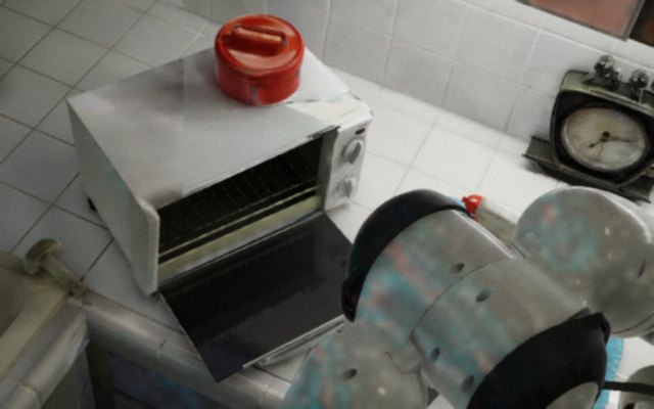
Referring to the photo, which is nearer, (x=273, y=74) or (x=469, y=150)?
(x=273, y=74)

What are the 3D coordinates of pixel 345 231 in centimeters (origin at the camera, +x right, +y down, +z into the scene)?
(2.8, 4.0, 142.4)

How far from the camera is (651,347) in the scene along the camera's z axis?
4.425ft

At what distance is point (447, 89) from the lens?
62.13 inches

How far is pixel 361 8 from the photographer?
153.6 cm

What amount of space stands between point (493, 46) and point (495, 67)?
0.04 meters

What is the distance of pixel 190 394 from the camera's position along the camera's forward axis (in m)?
1.33

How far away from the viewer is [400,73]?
1.60m

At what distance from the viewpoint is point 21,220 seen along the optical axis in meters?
1.38

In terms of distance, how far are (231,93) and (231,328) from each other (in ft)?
1.03

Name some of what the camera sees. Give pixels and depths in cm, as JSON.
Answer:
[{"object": "mushroom-shaped utensil", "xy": [34, 262], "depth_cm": 127.6}, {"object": "red container lid", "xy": [268, 39], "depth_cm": 126.4}, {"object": "white oven", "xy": [150, 148], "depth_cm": 122.2}]

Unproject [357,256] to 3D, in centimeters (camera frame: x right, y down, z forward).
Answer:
(2.3, 3.9, 71.7)

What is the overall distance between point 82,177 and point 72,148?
0.11m

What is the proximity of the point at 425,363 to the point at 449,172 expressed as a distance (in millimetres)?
876

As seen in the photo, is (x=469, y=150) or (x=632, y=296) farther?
(x=469, y=150)

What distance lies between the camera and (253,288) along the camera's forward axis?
4.279 ft

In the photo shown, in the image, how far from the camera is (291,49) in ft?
4.21
